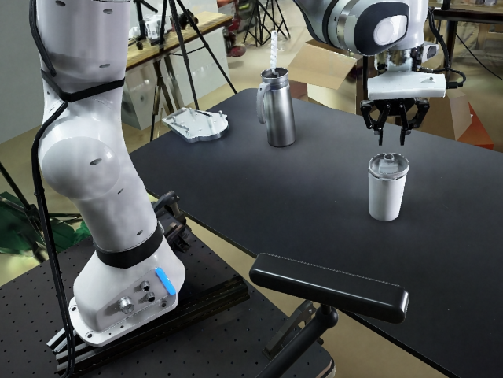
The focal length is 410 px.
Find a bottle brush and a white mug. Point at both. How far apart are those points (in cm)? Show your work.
Bottle brush: pixel (275, 34), depth: about 118.8 cm
White mug: pixel (383, 195), depth: about 94.7 cm
Difference in the image plane: about 51.4 cm
Depth difference = 118.8 - 94.7 = 24.1 cm
Straight-line distance = sqrt(difference in the image plane^2 + depth difference^2) = sqrt(51.4^2 + 24.1^2) = 56.8 cm
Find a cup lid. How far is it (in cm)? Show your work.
Pixel: (394, 168)
Edges: (368, 166), (408, 166)
Apparent span = 408 - 368 = 40 px
Real span: about 8.6 cm
Depth = focal length * real span / apparent span = 410 * 8.6 / 40 = 88.2 cm
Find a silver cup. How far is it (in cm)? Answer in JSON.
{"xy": [281, 124], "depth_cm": 127.1}
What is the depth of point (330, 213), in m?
1.05
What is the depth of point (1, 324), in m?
0.86
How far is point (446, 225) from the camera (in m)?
0.96
